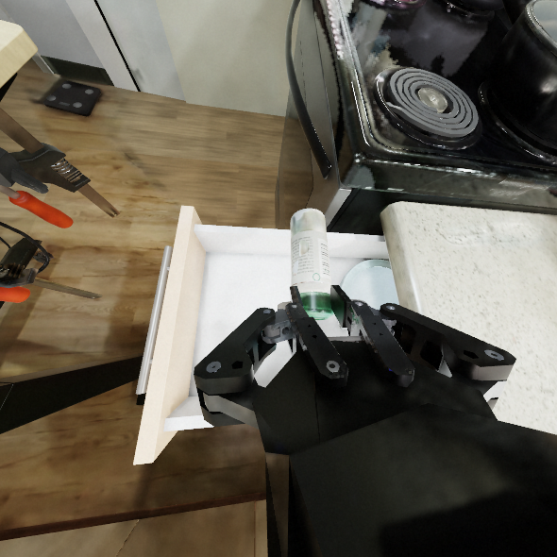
Going straight from the small spice jar seen at (313, 263) to the oven seen at (321, 192) covers 21.8 cm.
The photo places the oven seen at (321, 192) at a depth of 32.7 cm.
Judging by eye, the small spice jar seen at (313, 263) is 17.2 cm from the camera.
The distance between the lens and the spot at (170, 229) is 111.6 cm.
The distance between the camera and the spot at (49, 227) comes out to 104.4 cm.
In this image, the depth of the spot at (128, 403) is roughly 86.6 cm.
The additional distance from the camera to the spot at (358, 346), beyond the spot at (473, 472), is 6.1 cm.
Looking through the camera, the spot at (114, 505) is about 77.3 cm away.
